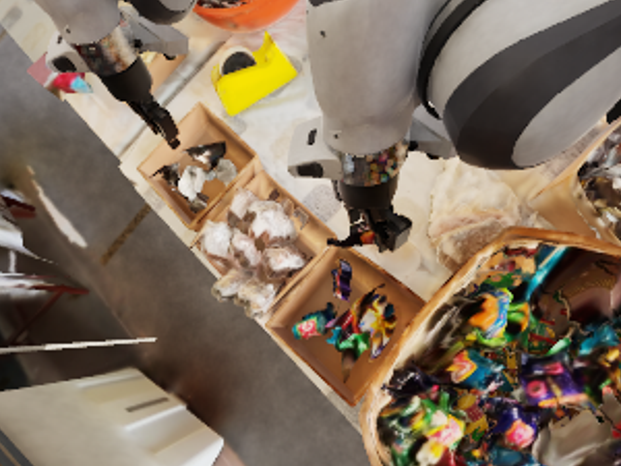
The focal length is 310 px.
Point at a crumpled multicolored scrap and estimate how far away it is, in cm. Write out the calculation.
Pixel: (381, 315)
Edge pixels: (352, 305), (384, 346)
Apparent size = sqrt((384 - 352)**2 + (346 - 305)**2) = 52 px
Real size ~ 10.0 cm
Distance from the camera = focal length * real size / apparent size = 310 * 10.0 / 52 = 59.6 cm
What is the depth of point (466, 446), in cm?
51.3
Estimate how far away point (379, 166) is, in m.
0.30
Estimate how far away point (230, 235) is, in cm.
65.4
